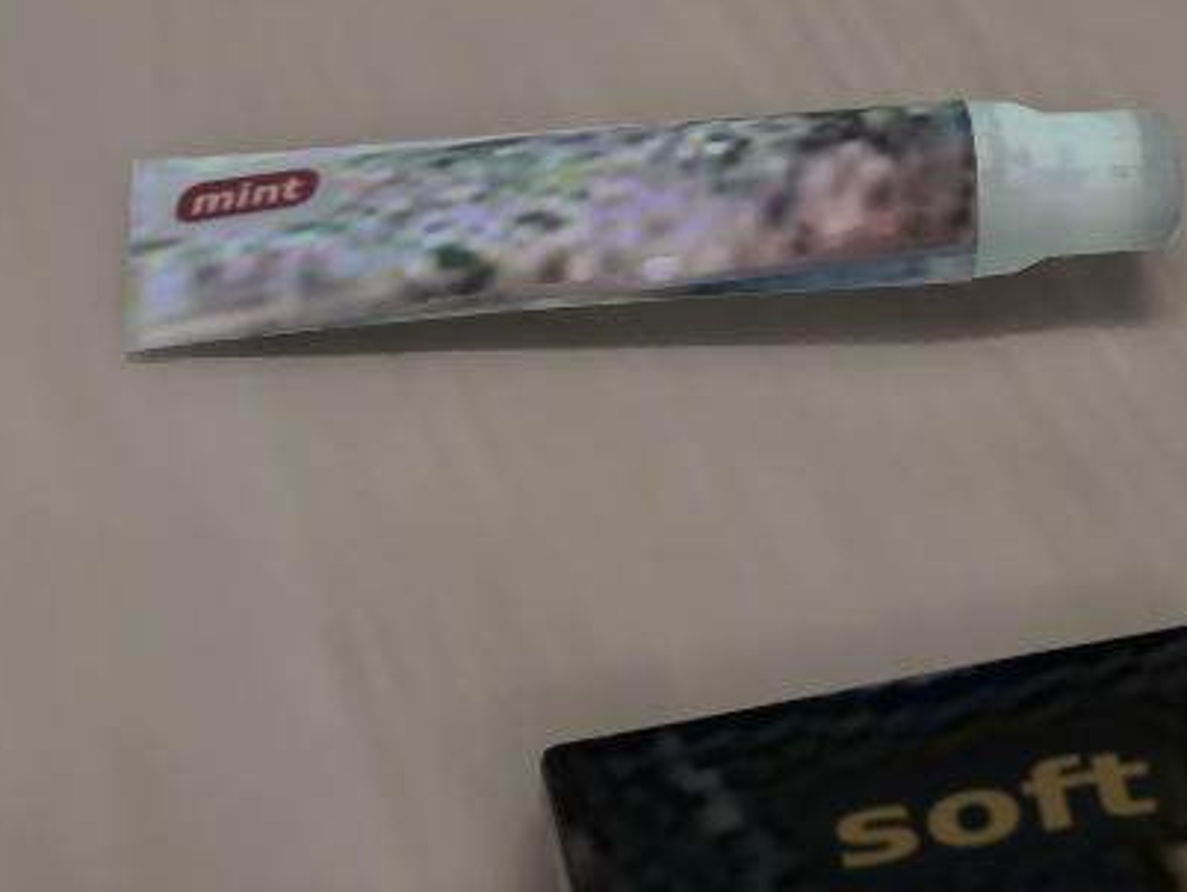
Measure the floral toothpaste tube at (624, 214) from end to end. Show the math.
Real span ≈ 15.1 cm
Endpoints: (127, 256), (977, 185)
Span in the image = √((977 - 127)² + (256 - 185)²) = 853 px
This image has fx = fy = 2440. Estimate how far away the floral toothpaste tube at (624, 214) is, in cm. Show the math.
Depth = focal length × real span / span in the image = 2440 × 15.1 / 853 = 43.2 cm
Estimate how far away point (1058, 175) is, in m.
0.41
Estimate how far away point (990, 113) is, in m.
0.42
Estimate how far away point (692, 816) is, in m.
0.33
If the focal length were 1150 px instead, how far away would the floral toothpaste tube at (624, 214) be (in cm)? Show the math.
Depth = focal length × real span / span in the image = 1150 × 15.1 / 853 = 20.4 cm
